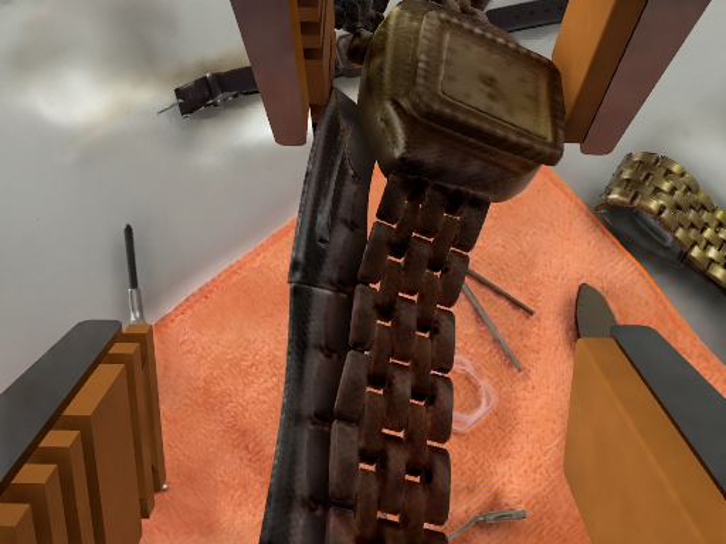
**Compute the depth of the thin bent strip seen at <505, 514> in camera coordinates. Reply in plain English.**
The thin bent strip seen at <505, 514> appears at a camera distance of 25.3 cm.

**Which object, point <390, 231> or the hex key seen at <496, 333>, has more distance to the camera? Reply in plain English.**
From the camera's viewpoint, the farther of point <390, 231> and the hex key seen at <496, 333> is the hex key seen at <496, 333>.

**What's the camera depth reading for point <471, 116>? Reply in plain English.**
The estimated depth of point <471, 116> from the camera is 9.0 cm.

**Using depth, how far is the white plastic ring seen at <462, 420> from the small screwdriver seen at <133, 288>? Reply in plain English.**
distance from the white plastic ring seen at <462, 420> to the small screwdriver seen at <133, 288> is roughly 12.5 cm

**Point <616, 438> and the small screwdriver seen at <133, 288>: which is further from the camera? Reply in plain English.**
In this photo, of point <616, 438> and the small screwdriver seen at <133, 288>, the more distant one is the small screwdriver seen at <133, 288>.

